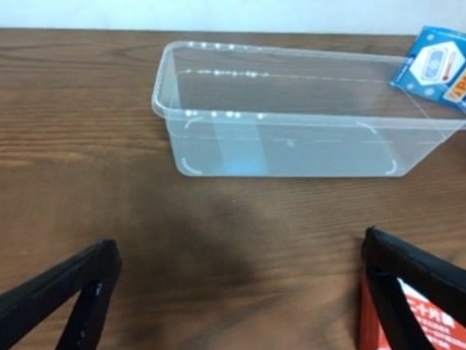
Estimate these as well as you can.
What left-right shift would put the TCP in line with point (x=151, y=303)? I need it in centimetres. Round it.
7 centimetres left
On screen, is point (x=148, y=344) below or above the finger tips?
below
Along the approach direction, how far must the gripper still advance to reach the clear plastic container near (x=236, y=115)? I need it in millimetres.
around 126 millimetres
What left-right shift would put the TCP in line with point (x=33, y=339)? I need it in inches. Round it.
6 inches left
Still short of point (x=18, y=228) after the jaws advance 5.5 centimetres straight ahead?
yep
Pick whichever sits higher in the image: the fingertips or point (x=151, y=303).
the fingertips
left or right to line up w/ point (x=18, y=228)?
left
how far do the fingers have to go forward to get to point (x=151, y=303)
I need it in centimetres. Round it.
around 5 centimetres
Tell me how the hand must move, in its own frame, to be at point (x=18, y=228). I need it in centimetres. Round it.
20 centimetres left; 8 centimetres down; 10 centimetres forward
